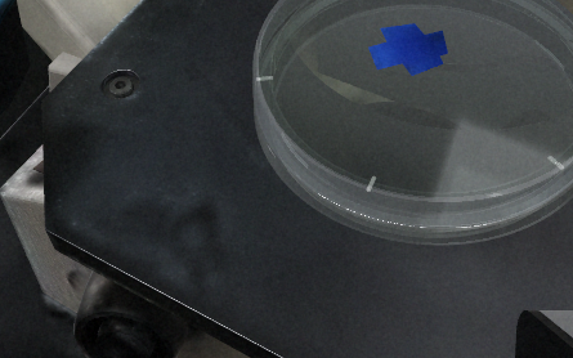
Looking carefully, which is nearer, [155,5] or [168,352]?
[155,5]

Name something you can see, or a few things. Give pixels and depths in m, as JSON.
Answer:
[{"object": "petri dish", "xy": [533, 216], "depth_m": 0.202}]

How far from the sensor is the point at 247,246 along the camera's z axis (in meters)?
0.21

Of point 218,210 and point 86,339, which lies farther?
point 86,339

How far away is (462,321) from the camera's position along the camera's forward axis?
19.5 centimetres

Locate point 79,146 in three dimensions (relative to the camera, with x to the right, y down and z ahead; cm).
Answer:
(-6.0, -1.0, 23.3)

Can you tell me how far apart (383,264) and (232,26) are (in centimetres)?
9.8

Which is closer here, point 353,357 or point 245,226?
point 353,357

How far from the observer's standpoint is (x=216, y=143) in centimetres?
23.1

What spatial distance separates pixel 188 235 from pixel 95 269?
0.090 ft

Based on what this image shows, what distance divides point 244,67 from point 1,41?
0.08 metres

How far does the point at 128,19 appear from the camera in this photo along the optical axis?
0.27 m

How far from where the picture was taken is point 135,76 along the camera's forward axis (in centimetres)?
25.1

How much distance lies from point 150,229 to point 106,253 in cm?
1.3

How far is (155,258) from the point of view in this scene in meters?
0.21

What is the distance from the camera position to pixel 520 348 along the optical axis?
0.410 feet

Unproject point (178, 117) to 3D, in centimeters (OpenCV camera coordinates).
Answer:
(-3.2, -1.8, 23.8)

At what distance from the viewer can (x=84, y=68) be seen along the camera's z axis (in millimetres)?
252
